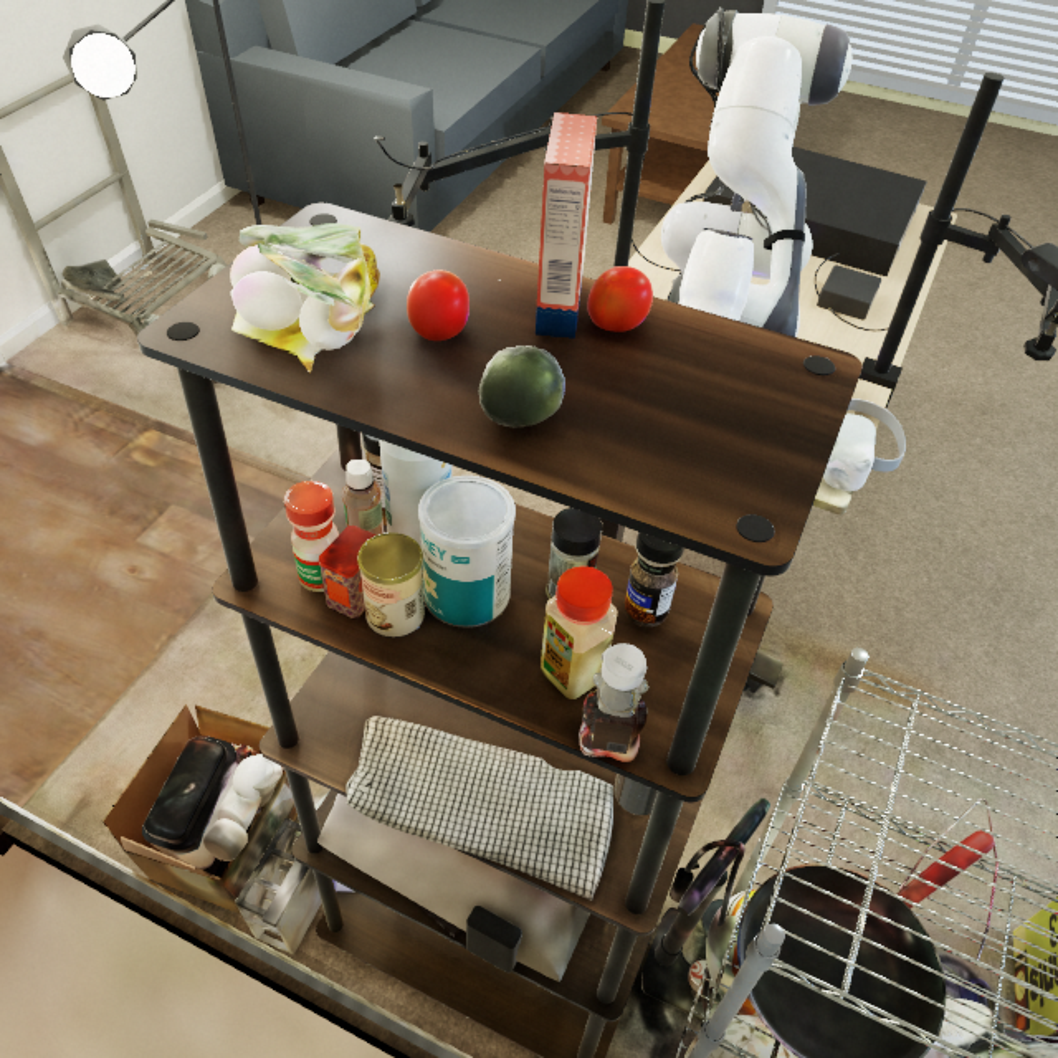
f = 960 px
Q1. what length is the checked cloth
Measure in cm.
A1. 36.5 cm.

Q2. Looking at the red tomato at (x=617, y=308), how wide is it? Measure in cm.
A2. 5.9 cm.

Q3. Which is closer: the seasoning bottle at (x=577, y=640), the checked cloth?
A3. The seasoning bottle.

